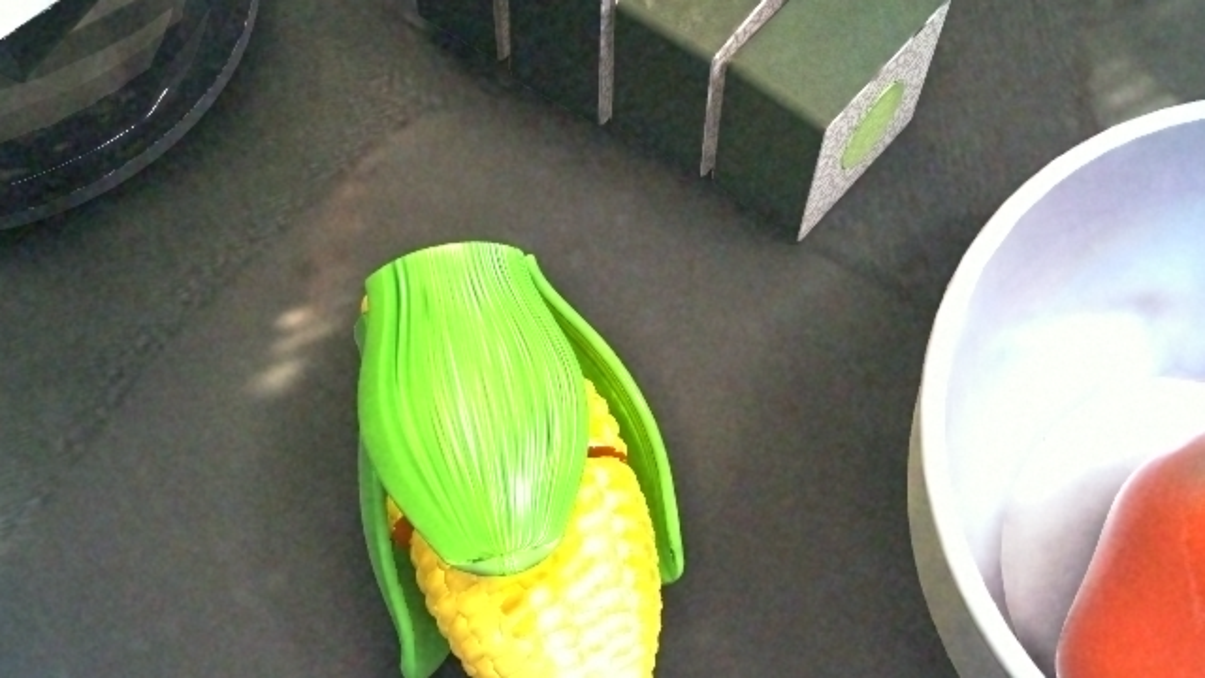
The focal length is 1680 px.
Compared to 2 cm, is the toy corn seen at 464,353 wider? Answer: Yep.
